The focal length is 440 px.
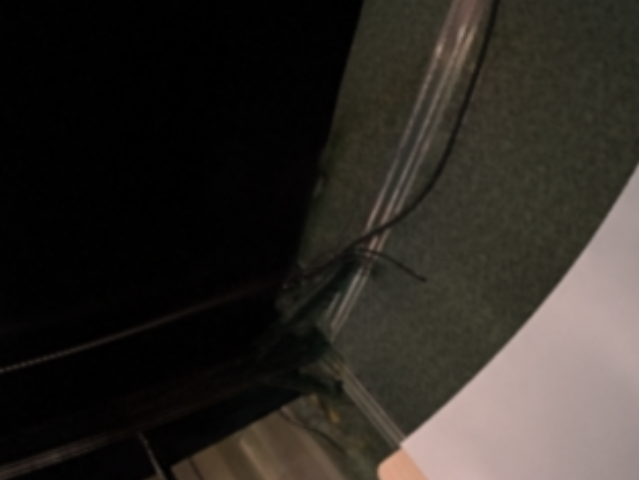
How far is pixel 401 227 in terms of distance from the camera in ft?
3.68

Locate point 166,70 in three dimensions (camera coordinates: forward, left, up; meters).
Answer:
(0.790, 0.289, 0.345)

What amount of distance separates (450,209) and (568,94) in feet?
1.27

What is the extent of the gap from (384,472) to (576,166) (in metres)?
0.67

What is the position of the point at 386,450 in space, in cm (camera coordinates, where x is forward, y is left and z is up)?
(127.1, -23.5, -65.5)

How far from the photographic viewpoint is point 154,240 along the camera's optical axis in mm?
992

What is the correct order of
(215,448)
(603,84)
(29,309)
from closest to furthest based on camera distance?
1. (603,84)
2. (29,309)
3. (215,448)

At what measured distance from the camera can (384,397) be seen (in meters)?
1.25

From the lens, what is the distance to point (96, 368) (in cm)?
105.8

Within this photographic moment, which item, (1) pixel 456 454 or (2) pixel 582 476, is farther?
(1) pixel 456 454

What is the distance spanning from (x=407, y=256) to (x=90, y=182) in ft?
2.55

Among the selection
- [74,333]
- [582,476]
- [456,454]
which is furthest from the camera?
[74,333]

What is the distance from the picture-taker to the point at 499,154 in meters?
0.89

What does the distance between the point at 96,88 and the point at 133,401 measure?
0.75 metres

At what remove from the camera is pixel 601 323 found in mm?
279

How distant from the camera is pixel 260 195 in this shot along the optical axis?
118.0 cm

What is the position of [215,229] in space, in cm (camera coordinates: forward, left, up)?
(111.9, 27.0, 2.9)

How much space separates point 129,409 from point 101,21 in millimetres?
883

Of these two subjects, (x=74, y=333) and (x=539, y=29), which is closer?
(x=539, y=29)

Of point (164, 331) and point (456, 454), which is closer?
point (456, 454)

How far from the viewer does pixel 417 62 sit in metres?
0.98

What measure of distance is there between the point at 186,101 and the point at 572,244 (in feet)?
2.78

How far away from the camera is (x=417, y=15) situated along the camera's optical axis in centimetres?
94.9
